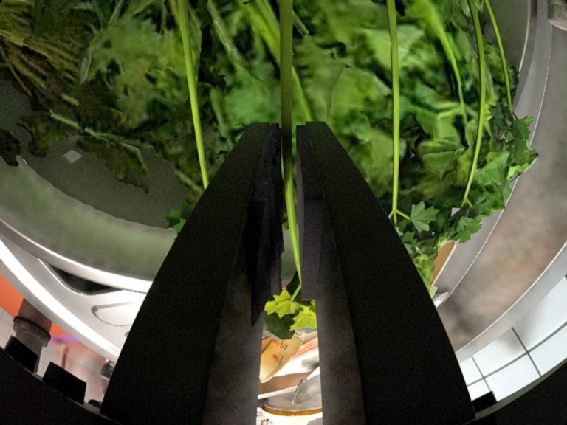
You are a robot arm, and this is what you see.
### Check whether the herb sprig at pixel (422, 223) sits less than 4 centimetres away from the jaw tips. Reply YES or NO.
NO.

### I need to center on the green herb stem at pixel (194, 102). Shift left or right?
Left.

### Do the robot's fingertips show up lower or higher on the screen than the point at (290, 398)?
Higher.

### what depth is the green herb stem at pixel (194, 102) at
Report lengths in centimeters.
9.0 centimetres.

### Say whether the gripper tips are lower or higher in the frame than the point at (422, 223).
Higher.

